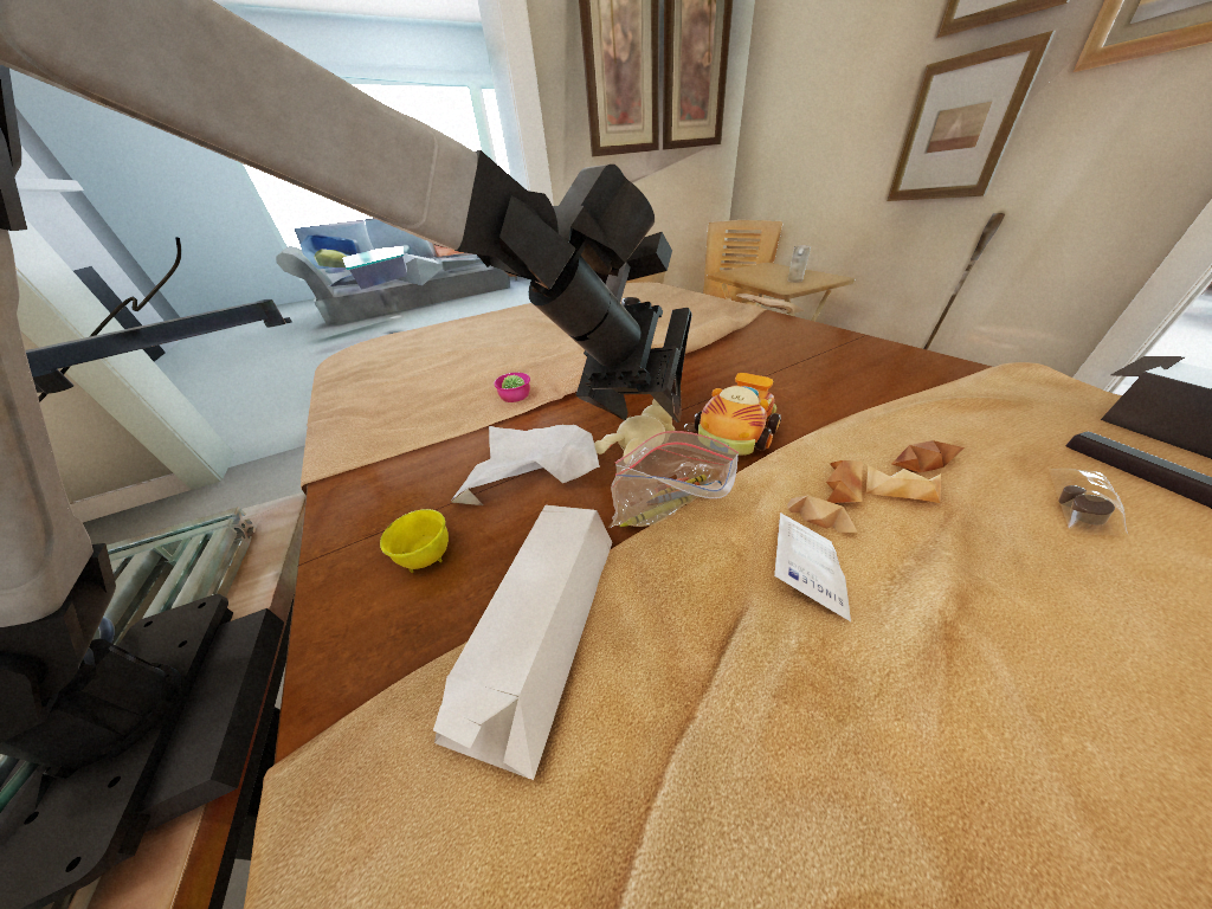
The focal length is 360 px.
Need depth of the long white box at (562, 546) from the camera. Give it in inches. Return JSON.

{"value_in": 12.4}

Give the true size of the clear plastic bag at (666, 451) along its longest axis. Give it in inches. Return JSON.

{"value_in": 5.3}

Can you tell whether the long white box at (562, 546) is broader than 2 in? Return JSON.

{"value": true}

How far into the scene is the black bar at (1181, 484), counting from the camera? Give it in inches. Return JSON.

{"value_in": 13.7}

